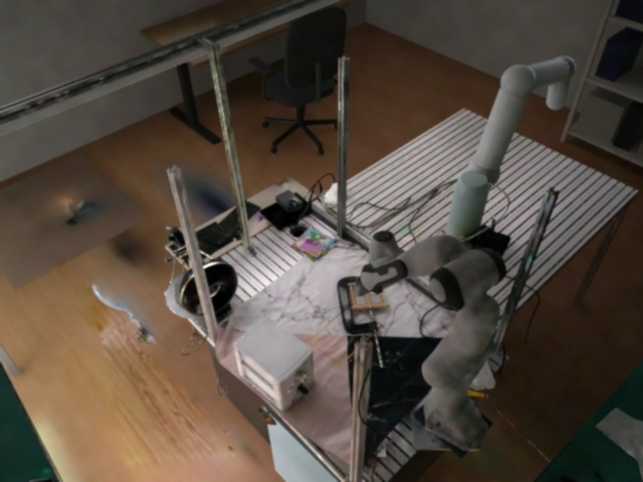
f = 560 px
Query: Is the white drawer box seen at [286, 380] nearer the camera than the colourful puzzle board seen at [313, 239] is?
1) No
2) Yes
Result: 2)
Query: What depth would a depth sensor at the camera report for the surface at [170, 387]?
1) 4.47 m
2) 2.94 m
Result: 2)
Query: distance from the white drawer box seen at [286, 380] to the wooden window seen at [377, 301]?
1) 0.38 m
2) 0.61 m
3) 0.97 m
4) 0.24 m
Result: 2)
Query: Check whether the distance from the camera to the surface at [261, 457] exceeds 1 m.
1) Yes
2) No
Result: 1)
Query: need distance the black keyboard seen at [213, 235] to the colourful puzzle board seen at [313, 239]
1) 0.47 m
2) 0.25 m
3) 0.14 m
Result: 1)
